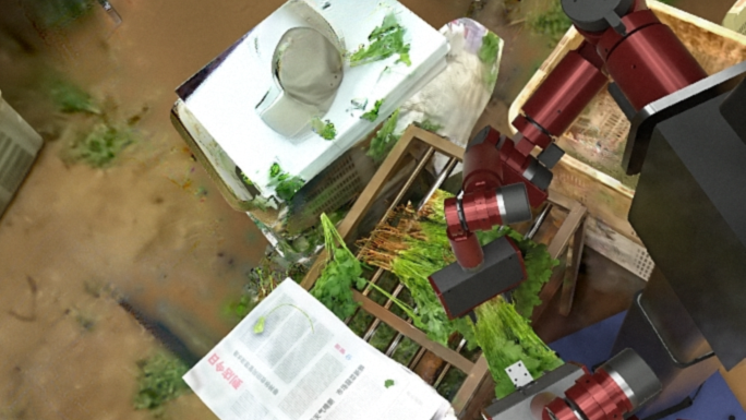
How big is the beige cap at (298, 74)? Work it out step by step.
True size ≈ 25.2 cm
Edge pixels: (260, 118), (329, 40)
Size in the image = √((329 − 260)² + (118 − 40)²) = 104 px
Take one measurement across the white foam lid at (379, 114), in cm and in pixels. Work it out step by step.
True size ≈ 47.7 cm
Edge pixels: (295, 183), (445, 61)
Size in the image = √((445 − 295)² + (183 − 61)²) = 193 px
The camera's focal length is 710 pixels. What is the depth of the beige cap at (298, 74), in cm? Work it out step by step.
Distance = focal length × true size ÷ size in the image = 710 × 25.2 ÷ 104 = 172.0 cm
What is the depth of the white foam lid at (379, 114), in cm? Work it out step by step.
Distance = focal length × true size ÷ size in the image = 710 × 47.7 ÷ 193 = 175.5 cm
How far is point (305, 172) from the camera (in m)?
1.699
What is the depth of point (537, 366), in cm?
117.1
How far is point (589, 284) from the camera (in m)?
2.217
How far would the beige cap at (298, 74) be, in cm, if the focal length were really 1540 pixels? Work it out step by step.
Distance = focal length × true size ÷ size in the image = 1540 × 25.2 ÷ 104 = 373.2 cm
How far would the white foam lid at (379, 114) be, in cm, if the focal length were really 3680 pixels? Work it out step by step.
Distance = focal length × true size ÷ size in the image = 3680 × 47.7 ÷ 193 = 909.5 cm
